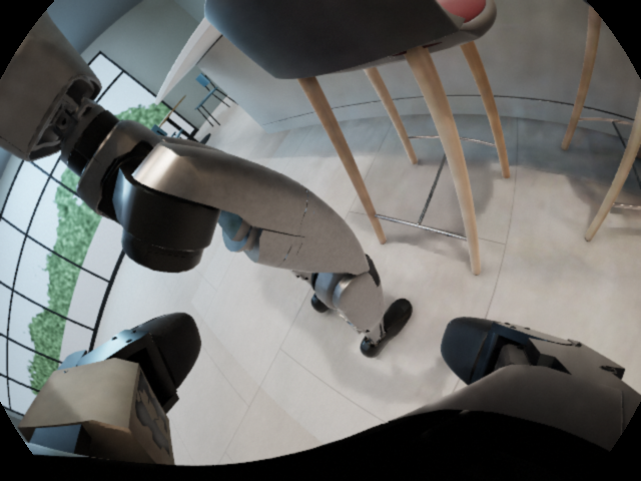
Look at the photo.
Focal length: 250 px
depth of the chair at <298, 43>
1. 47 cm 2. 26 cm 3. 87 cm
2
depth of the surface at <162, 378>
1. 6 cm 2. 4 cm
1
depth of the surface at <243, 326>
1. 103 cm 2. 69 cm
1
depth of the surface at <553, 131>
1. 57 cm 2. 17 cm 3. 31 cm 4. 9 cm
1
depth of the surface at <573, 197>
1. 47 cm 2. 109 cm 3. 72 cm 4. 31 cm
1
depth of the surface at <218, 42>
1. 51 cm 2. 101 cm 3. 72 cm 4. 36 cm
2
